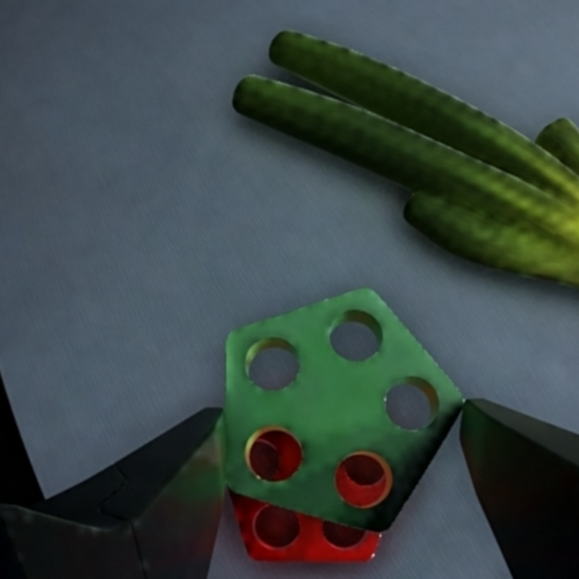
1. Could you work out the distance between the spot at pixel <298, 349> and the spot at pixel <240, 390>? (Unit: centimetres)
1.5 centimeters
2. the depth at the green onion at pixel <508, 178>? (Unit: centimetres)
15.2 centimeters
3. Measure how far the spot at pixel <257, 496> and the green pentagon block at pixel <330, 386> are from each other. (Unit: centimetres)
2.8 centimeters
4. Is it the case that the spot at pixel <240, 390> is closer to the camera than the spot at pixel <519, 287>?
Yes
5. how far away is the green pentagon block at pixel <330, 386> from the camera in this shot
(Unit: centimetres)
10.7 centimeters
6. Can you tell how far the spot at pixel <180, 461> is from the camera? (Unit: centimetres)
7.3 centimeters
